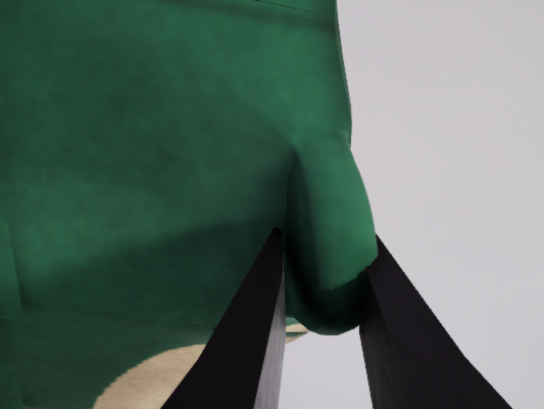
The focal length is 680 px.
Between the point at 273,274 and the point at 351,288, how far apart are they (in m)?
0.014

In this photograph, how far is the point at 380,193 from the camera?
0.739m

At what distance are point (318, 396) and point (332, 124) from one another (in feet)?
3.129

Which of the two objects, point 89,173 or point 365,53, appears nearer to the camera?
point 89,173

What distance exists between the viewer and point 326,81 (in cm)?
12.1

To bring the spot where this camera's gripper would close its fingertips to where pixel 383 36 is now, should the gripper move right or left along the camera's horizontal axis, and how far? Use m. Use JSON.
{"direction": "right", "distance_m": 0.090}

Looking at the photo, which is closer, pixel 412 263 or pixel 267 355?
pixel 267 355

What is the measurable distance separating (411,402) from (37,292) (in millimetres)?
100

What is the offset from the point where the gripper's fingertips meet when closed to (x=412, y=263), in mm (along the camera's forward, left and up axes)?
(673, -157, -61)

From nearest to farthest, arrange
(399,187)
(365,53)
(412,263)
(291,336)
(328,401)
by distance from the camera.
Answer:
1. (291,336)
2. (365,53)
3. (399,187)
4. (412,263)
5. (328,401)

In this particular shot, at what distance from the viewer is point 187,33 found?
11.9 centimetres

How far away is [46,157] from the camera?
0.137 m

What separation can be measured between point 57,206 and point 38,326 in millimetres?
47

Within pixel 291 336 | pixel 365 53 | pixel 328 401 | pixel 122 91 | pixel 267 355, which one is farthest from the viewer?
pixel 328 401

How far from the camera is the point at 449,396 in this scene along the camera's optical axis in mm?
93

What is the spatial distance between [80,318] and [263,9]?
96 millimetres

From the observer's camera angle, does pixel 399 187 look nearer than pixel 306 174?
No

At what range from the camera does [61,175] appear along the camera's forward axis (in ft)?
0.459

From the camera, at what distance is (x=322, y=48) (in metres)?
0.120

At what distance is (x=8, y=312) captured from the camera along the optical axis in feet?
0.528

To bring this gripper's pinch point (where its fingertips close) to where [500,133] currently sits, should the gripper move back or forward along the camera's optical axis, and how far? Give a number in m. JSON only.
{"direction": "forward", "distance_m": 0.535}

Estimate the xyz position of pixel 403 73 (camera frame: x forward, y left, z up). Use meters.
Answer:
(0.636, -0.123, 0.122)

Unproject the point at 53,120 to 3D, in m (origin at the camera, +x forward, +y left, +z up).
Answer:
(0.132, 0.042, 0.016)

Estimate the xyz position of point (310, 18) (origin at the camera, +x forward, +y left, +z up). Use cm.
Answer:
(11.9, -0.7, 3.2)

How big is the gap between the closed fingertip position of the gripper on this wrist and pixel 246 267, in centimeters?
2.0

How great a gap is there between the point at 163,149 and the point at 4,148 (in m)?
0.032

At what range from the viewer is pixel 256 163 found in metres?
0.127
